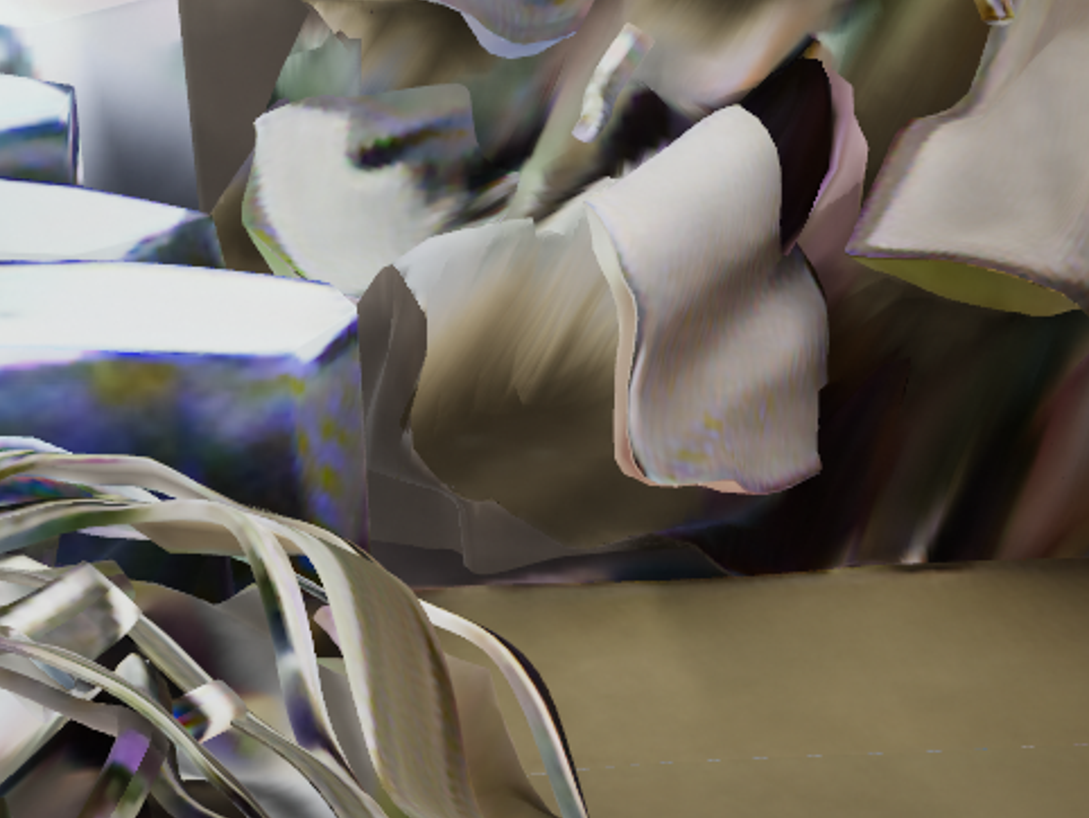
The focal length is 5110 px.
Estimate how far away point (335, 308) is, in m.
1.314
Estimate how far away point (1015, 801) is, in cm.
122.7
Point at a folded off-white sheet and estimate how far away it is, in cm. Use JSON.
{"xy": [719, 337], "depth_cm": 133.5}
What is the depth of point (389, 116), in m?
1.407
